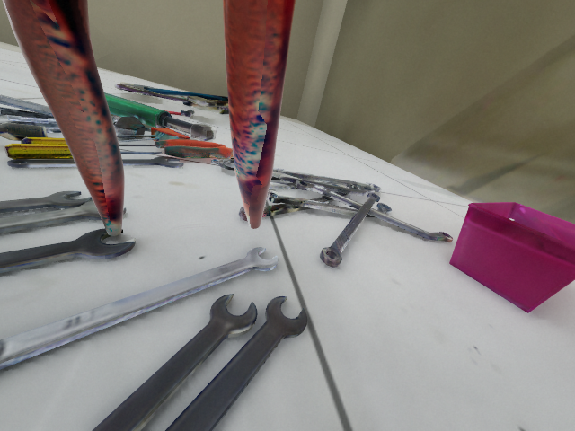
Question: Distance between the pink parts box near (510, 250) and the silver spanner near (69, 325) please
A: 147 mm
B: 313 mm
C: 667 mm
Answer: B

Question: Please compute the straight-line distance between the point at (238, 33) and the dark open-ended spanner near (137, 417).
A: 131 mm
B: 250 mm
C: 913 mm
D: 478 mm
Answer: A

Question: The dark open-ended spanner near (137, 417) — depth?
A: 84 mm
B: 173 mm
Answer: A

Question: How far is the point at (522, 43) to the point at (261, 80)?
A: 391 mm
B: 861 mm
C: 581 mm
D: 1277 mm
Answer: B

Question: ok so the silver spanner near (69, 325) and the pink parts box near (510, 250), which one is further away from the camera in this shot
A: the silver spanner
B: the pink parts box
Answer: B

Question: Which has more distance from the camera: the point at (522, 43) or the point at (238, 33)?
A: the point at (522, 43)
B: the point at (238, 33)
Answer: A

